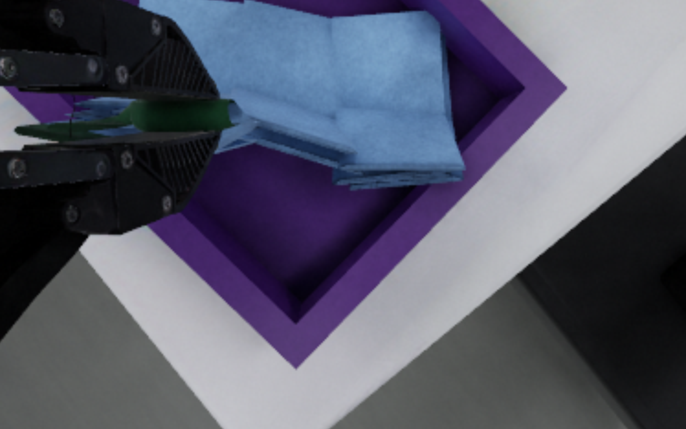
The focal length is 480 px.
how much deeper in the frame is the spot at 507,329 than the spot at 543,312
Answer in centimeters. A rough figure will do.
21

i need the depth for the spot at 246,149
Answer in centimeters. A rough figure will do.
38

The spot at 169,142 vs the spot at 664,360, which is nearer the lens?
spot at 169,142

Where along the depth axis is the spot at 195,81, counting from the camera? Answer in centimeters. A rough figure will do.
17

Depth reading at the spot at 600,250? Answer in centimeters. A rough figure will do.
93

What's the 3D distance the spot at 543,312 to the spot at 600,250? Answer in centimeters. A rough figure will do.
17

How distant is the spot at 246,149 from the spot at 169,142? Answer in centimeters. A rough figure will do.
23

